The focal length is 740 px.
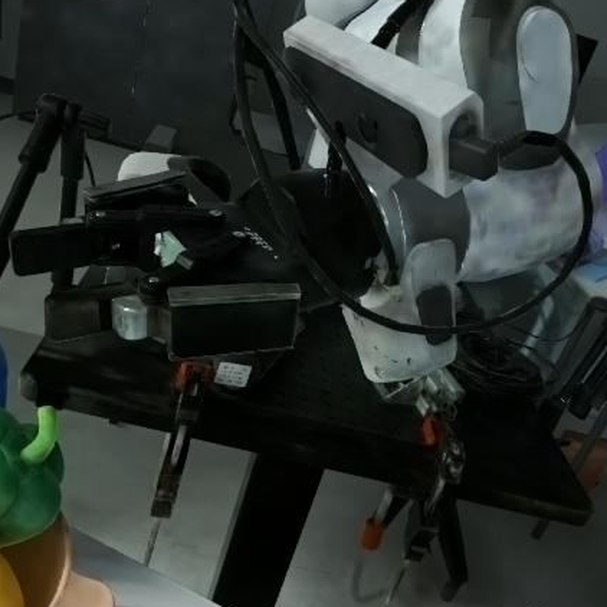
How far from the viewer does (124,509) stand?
1.626 metres

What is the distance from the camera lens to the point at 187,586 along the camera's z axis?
1482 mm

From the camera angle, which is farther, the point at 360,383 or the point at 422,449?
the point at 360,383

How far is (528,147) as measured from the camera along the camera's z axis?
413 millimetres

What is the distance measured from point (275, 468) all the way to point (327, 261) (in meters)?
0.497

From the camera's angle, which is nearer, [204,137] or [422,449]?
[422,449]

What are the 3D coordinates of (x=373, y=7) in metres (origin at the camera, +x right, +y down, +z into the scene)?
(0.047, -0.199, 0.510)

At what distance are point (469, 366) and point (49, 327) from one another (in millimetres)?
686

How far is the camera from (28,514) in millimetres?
250

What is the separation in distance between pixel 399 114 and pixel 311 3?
0.524 m

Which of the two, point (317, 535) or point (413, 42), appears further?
point (317, 535)

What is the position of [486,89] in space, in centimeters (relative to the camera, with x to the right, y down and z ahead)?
(9.8, -11.4, 40.3)

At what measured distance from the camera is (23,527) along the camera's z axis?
0.825ft

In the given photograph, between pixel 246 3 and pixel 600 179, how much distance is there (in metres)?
0.247

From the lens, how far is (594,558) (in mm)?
1957

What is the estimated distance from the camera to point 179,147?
160.3 cm

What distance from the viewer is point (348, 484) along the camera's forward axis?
194.6 centimetres

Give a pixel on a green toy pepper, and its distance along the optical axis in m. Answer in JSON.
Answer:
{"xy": [25, 463], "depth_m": 0.257}
